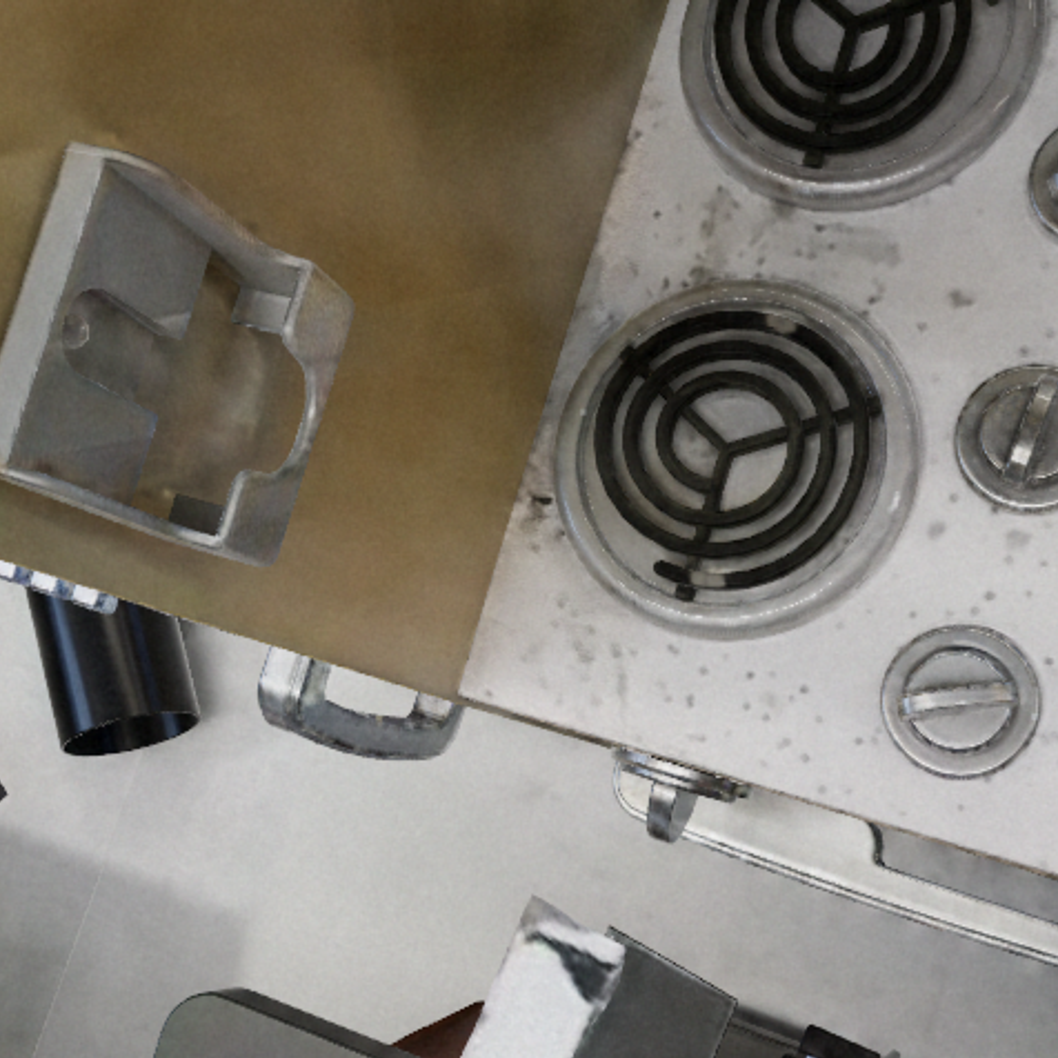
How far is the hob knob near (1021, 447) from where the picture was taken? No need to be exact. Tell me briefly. Looks like 0.50 metres.
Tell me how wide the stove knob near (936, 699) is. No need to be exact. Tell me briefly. About 0.04 metres across.
